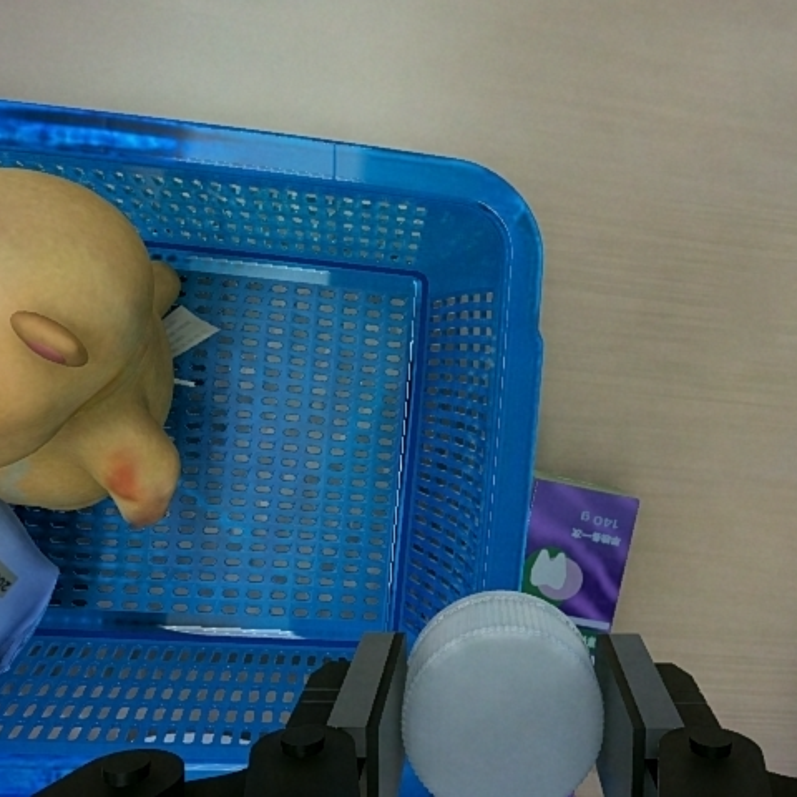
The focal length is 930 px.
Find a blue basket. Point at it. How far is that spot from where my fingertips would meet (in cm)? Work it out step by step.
Where the fingertips would meet: at (501, 705), depth ≈ 14.7 cm
Blue basket: at (464, 206), depth ≈ 38.9 cm
Ahead = object depth - fingertip depth = 38.9 - 14.7 = 24.2 cm
Right of the fingertips ≈ -1.8 cm
Down from the fingertips ≈ -13.0 cm
Total distance = sqrt(ahead^2 + right^2 + down^2) = sqrt(24.2^2 + (-1.8)^2 + (-13.0)^2) = 27.5 cm
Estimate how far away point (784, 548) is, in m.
0.527
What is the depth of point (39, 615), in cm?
40.5
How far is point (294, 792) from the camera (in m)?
0.098
